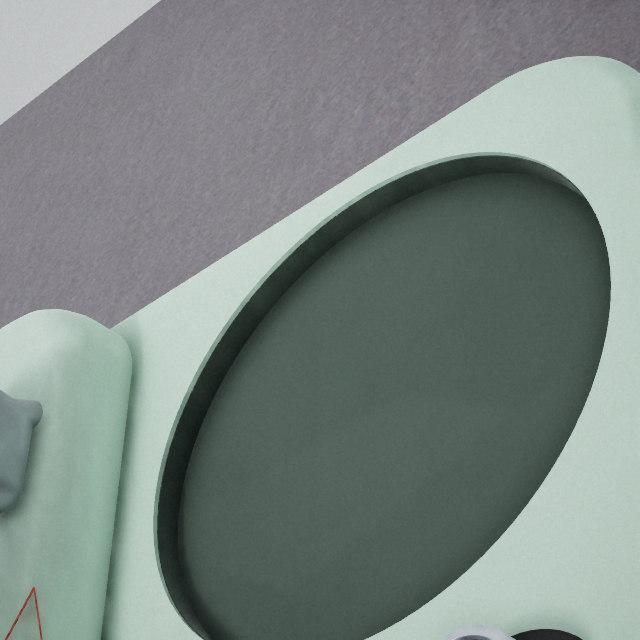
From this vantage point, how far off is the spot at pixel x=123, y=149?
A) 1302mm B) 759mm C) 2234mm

B)

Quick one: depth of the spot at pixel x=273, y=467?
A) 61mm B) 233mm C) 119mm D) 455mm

D)

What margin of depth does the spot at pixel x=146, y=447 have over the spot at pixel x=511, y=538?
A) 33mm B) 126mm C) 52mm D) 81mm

B)

